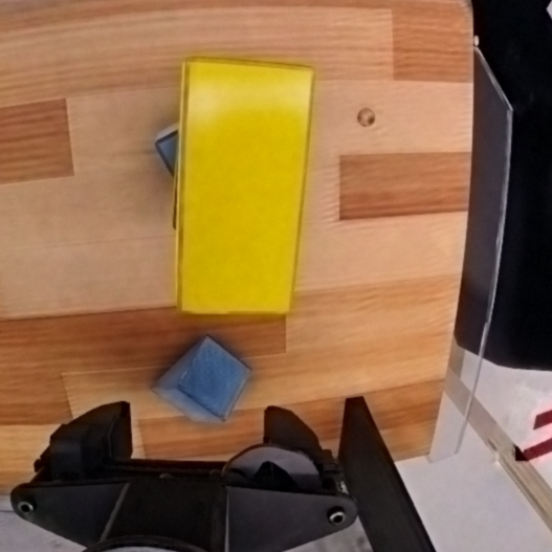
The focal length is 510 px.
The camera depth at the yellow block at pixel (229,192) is 11.2 centimeters.
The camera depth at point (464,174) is 21.9 centimeters.
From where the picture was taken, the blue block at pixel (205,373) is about 21.6 centimeters away.
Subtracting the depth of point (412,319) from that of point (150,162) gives -5.1 centimeters.
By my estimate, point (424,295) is 23.8 centimeters from the camera.
